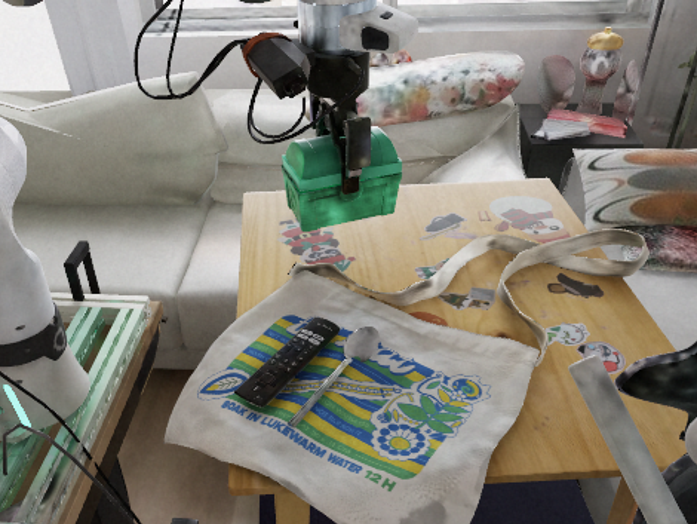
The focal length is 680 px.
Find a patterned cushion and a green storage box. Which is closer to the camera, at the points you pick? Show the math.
Patterned cushion: pixel (614, 174), depth ≈ 195.3 cm
Green storage box: pixel (312, 202), depth ≈ 85.1 cm
Depths: 85.1 < 195.3
Closer: green storage box
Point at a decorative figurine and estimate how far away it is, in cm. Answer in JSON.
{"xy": [599, 51], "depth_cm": 222.6}
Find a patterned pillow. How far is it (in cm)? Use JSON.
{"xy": [441, 86], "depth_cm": 215.5}
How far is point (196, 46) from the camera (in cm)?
249.4
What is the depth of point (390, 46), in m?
0.719
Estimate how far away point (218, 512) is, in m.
1.769
